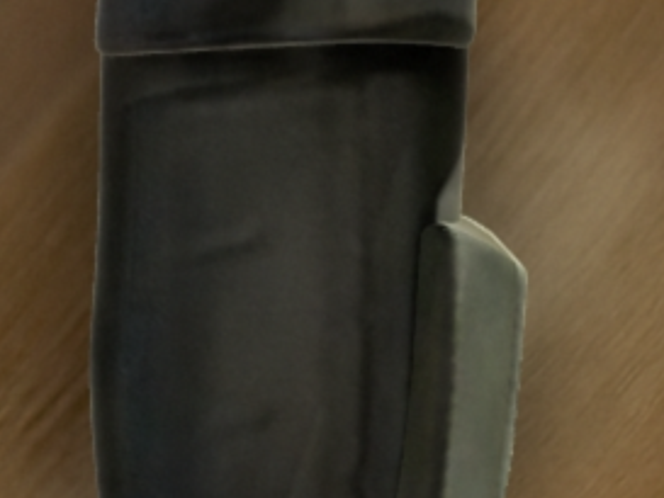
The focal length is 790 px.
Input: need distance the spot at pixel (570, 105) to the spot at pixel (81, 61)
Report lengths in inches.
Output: Around 3.3 inches.
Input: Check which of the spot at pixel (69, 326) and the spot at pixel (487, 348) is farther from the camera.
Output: The spot at pixel (69, 326).
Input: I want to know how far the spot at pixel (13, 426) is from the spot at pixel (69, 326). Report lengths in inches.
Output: Around 0.9 inches.
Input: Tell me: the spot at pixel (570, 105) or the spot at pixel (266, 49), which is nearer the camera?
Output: The spot at pixel (266, 49).
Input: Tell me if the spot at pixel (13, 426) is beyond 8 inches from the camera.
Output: No.
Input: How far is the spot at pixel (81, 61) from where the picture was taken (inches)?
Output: Around 4.8 inches.
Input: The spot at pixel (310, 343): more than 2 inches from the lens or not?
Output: Yes.
